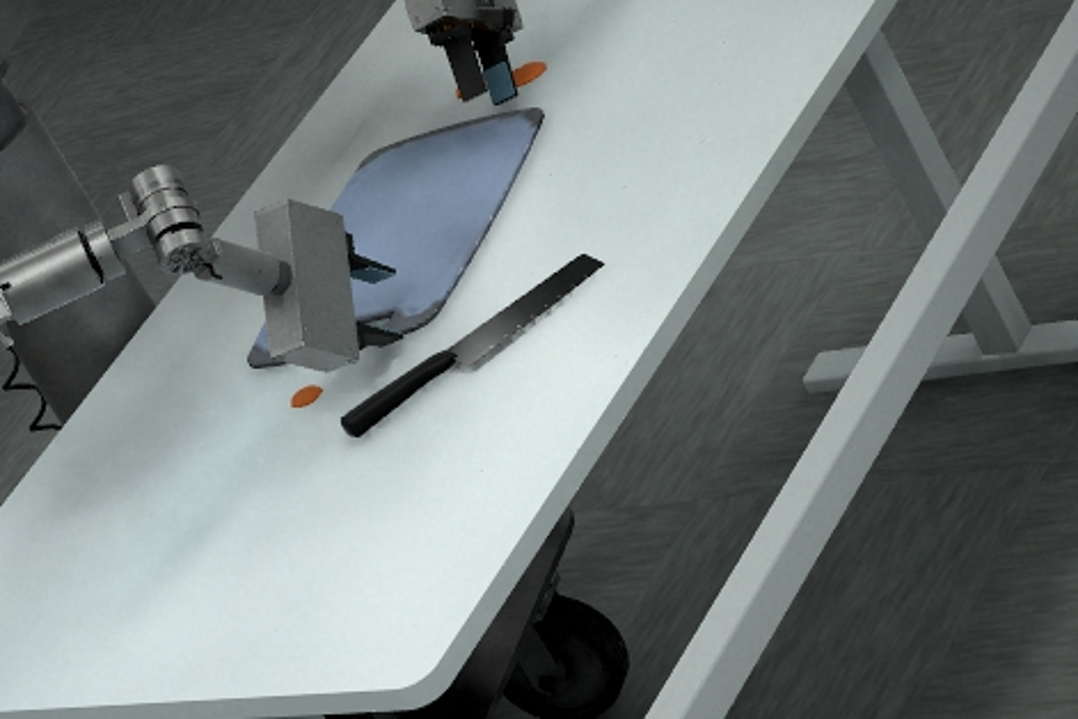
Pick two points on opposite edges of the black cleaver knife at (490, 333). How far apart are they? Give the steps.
Real size ≈ 30.2 cm
Edge pixels: (345, 431), (598, 261)
Size in the image = √((598 − 345)² + (431 − 261)²) = 305 px
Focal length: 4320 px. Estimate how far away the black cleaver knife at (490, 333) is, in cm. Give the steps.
Depth = focal length × real size / size in the image = 4320 × 30.2 / 305 = 427.8 cm
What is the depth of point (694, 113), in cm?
436.9
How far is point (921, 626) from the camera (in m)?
4.877
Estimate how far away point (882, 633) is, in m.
4.904
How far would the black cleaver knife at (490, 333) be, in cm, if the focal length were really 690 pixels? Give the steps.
Depth = focal length × real size / size in the image = 690 × 30.2 / 305 = 68.3 cm
